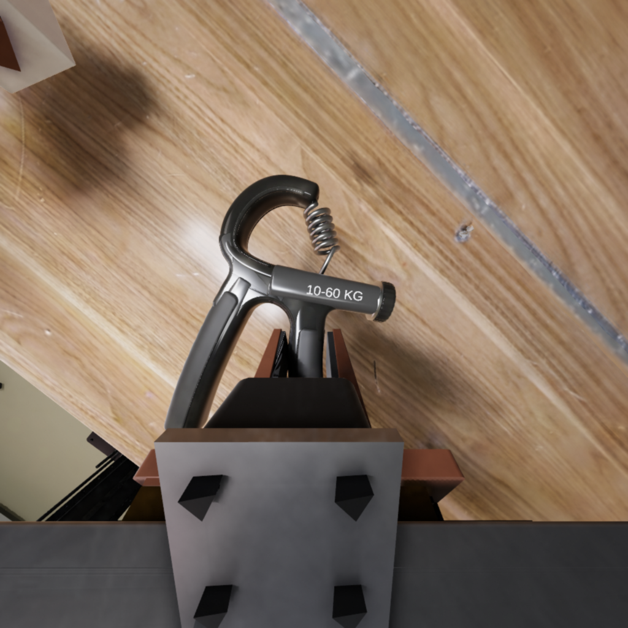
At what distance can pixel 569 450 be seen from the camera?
0.739 ft

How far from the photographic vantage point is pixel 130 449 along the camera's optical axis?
0.23m

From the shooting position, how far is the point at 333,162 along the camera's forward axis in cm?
19.0

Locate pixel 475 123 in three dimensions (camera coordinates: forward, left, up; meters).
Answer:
(0.185, -0.155, 0.182)

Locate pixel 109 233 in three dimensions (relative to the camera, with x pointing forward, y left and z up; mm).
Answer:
(199, 210, 83)

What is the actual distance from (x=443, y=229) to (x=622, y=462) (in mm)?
349

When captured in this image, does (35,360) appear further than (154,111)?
Yes

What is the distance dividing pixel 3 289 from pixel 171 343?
0.603 ft

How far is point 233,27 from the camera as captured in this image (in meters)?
0.18

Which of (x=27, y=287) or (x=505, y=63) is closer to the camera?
(x=505, y=63)

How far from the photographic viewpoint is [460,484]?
231 mm

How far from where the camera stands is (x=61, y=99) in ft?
0.60

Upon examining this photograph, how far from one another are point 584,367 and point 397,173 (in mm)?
294

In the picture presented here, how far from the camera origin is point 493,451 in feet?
0.74

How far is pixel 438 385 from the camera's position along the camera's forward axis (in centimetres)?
21.6

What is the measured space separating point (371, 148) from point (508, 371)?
0.909 ft
